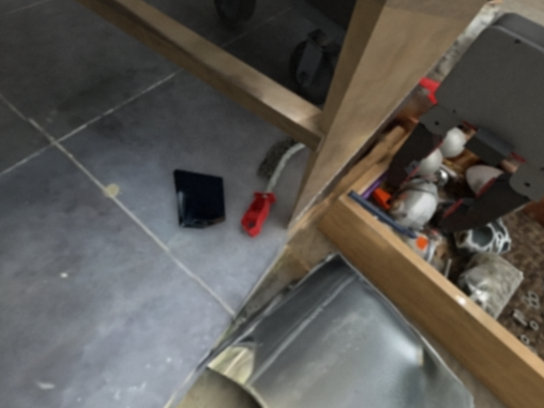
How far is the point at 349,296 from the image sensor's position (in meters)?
0.472

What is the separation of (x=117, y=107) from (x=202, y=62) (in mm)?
346

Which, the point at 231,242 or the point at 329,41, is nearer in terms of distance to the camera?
the point at 231,242

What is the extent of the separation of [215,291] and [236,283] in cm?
3.2

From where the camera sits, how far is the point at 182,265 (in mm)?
503

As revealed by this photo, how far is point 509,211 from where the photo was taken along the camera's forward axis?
1.624 feet

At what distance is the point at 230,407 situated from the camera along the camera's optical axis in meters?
0.460

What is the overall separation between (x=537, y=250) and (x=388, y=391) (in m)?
0.439

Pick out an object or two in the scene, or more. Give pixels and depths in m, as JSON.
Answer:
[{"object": "black phone", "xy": [209, 193], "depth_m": 0.562}, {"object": "wire brush", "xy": [274, 166], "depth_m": 0.615}]

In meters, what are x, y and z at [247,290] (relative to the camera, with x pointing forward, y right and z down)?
(0.512, -0.045, 0.116)

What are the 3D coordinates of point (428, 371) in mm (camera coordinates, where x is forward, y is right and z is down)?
(468, 174, 186)

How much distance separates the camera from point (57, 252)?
0.462m

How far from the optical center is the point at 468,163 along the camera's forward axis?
73.9cm

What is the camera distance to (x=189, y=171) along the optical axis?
0.572 metres

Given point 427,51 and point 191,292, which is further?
point 191,292

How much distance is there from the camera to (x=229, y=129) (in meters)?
0.653

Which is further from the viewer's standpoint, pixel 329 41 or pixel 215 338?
pixel 329 41

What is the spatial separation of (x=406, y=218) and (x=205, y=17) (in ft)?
2.288
